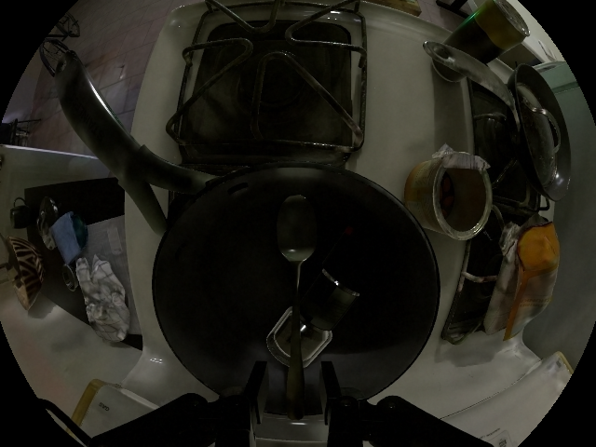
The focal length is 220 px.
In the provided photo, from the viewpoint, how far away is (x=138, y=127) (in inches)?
7.94

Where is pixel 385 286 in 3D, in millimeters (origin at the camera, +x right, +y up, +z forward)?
(74, -53, 168)

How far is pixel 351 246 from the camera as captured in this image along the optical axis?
0.465 ft

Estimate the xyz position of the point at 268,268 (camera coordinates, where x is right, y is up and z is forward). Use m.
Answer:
(-0.025, -0.039, 0.180)

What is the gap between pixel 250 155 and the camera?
0.231 meters

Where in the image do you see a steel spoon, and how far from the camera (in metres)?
[294,226], 0.172 metres

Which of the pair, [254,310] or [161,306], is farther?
[254,310]

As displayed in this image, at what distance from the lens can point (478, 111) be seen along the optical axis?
8.86 inches

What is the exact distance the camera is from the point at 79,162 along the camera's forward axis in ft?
2.561

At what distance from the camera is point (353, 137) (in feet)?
0.720

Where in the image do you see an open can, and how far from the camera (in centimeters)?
[479,203], 17.9 centimeters

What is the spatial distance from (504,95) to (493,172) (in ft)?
0.604

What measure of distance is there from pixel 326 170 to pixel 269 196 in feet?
0.285

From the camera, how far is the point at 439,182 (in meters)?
0.161

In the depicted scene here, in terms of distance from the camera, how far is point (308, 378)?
0.147 meters

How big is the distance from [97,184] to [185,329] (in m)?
0.548

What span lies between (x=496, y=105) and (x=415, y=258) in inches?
14.69

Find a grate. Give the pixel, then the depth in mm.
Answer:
(186, 56), 177 mm

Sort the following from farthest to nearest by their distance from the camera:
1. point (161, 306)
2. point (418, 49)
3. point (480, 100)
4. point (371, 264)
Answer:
point (480, 100) → point (418, 49) → point (371, 264) → point (161, 306)

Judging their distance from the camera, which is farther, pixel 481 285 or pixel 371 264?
pixel 481 285
